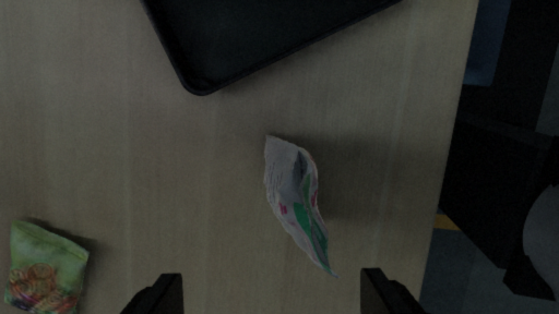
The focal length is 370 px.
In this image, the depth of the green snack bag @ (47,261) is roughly 41.5 cm.
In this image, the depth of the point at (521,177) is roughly 40.0 cm.
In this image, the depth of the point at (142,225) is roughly 42.3 cm.
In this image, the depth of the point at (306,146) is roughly 39.0 cm.
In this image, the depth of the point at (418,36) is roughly 35.7 cm.
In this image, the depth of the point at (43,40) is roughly 37.8 cm.
